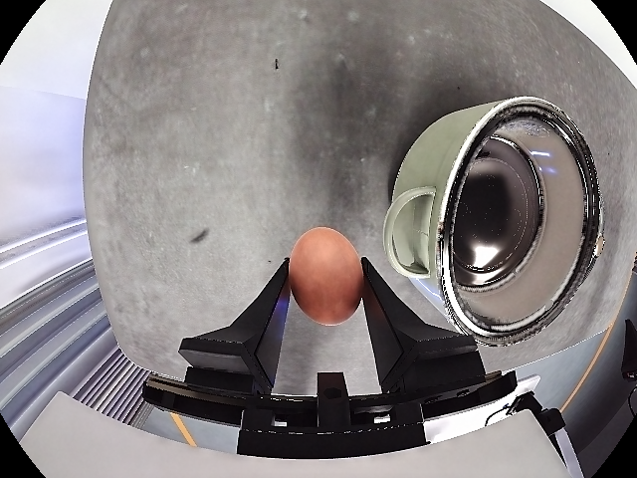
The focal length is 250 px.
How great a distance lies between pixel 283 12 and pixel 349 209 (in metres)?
0.274

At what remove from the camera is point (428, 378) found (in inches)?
2.82

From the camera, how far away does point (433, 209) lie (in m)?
0.166

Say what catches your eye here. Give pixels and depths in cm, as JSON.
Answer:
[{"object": "brown egg", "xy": [322, 266], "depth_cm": 12.0}, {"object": "green pot", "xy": [531, 234], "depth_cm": 24.7}]

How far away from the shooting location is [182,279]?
31.6 centimetres

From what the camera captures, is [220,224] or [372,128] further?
[220,224]

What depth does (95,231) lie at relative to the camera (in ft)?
0.979

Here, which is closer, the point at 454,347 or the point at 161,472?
the point at 161,472

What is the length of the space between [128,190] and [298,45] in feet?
0.985

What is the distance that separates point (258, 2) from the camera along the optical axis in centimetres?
21.7

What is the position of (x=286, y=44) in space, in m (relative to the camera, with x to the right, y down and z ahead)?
(-0.039, -0.235, 0.237)

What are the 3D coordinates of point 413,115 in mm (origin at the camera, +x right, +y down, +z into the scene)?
(114, -148, 259)

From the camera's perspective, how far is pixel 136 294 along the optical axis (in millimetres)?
325

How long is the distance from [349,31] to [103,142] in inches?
15.17

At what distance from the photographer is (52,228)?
0.578 m

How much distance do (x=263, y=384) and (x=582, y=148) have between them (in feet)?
1.113

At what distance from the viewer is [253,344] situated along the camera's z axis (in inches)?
3.44

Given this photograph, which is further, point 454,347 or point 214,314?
point 214,314
